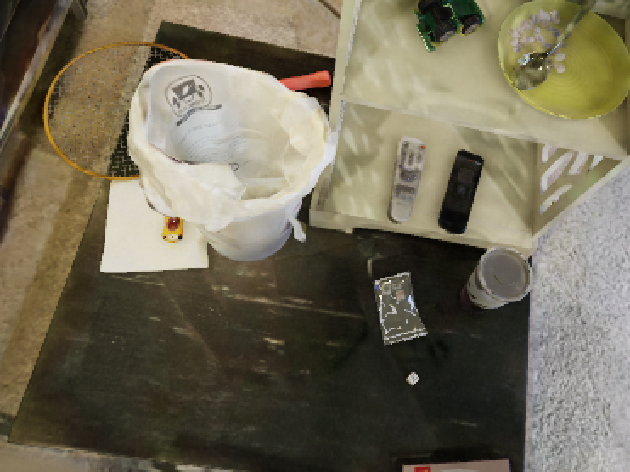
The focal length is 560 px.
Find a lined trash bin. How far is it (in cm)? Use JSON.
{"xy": [202, 153], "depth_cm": 85.2}
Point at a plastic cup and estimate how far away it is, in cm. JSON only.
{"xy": [511, 270], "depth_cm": 89.7}
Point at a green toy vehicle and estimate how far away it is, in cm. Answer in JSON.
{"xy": [433, 28], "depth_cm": 69.7}
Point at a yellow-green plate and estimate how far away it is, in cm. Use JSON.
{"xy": [603, 77], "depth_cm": 75.1}
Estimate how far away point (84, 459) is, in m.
1.176
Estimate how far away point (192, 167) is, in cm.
68.2
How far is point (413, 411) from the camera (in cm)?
94.3
